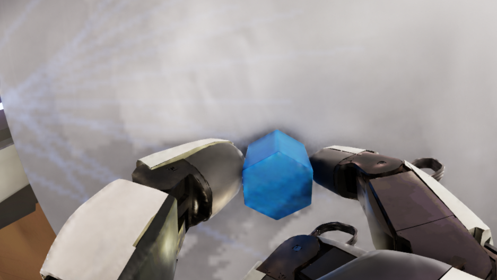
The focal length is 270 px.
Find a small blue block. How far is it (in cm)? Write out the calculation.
Position in the image: (266, 187)
Edge pixels: (241, 174), (312, 174)
Span in pixels = 312 − 241 = 71 px
True span ≈ 2.9 cm
Distance = focal length × true span / span in pixels = 270 × 2.9 / 71 = 11.0 cm
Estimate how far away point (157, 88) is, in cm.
14.1
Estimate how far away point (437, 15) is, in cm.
13.3
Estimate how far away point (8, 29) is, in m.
0.13
